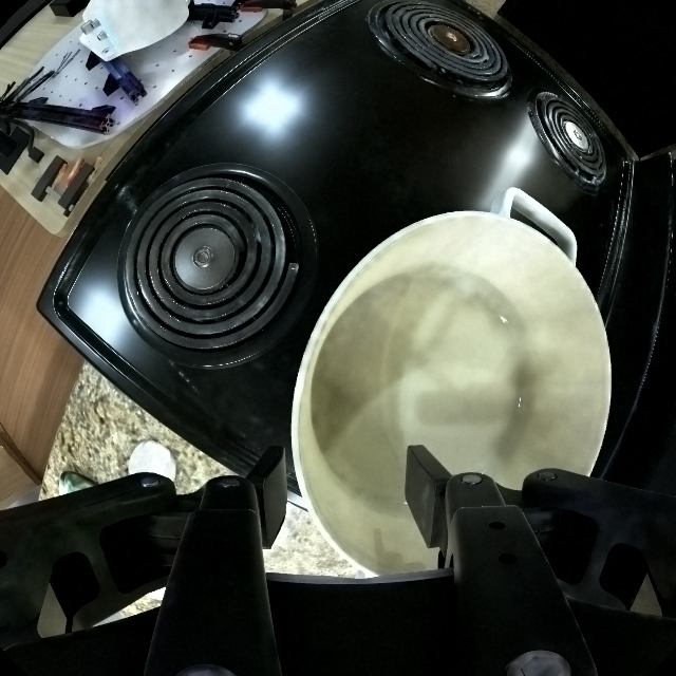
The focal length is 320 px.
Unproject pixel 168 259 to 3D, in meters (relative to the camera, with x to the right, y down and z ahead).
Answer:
(-0.141, -0.066, 0.232)

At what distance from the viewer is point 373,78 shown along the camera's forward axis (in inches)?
10.71

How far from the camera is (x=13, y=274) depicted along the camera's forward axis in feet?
3.06

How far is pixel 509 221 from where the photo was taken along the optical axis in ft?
0.55

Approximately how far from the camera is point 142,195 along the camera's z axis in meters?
0.24

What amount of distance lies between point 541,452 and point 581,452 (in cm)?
4.2

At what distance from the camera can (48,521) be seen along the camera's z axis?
1.23 inches

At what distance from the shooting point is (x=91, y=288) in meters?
0.23

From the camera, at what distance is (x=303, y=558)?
31.8cm

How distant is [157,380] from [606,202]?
2.089 ft

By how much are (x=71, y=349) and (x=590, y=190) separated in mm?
1684

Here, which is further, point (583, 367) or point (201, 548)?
point (583, 367)

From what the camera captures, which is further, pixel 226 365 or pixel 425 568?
pixel 226 365

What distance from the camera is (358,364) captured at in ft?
0.83

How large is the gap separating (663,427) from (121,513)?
1.201 ft

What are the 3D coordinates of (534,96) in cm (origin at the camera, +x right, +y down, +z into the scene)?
(28.9, -35.4, 30.3)

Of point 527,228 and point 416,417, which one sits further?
point 416,417
